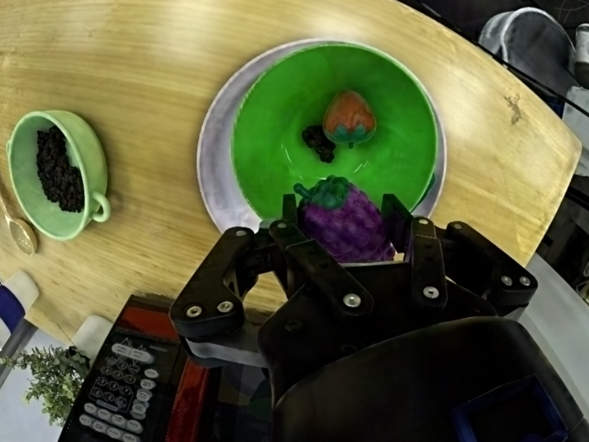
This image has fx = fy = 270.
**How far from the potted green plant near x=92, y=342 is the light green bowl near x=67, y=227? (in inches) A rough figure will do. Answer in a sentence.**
A straight line from the light green bowl near x=67, y=227 to the potted green plant near x=92, y=342 would be 8 in long.

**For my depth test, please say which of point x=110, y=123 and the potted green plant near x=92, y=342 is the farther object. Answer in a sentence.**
From the camera's viewpoint, the farther of point x=110, y=123 and the potted green plant near x=92, y=342 is the potted green plant near x=92, y=342.

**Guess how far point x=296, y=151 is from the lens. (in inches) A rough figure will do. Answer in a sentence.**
The depth of point x=296, y=151 is 10 in.

